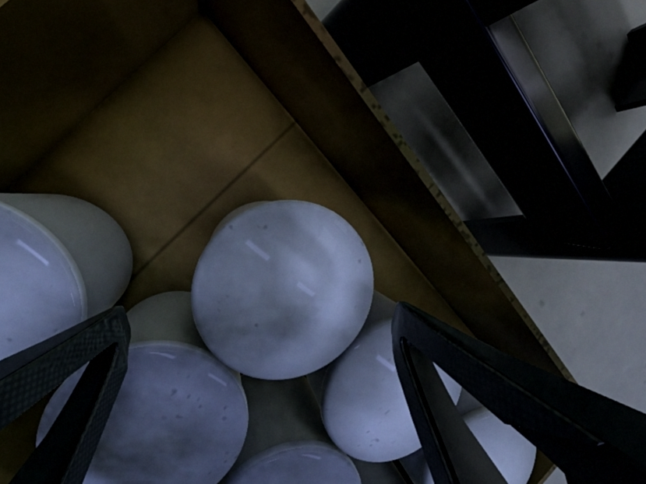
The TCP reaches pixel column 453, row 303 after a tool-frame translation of 6.6 in right, 3.8 in down and 4.4 in forward.
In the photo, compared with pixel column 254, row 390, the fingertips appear higher.
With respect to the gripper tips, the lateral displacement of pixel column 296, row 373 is 0.6 in right.
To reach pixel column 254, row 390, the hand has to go left.
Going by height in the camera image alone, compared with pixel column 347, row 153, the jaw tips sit lower.
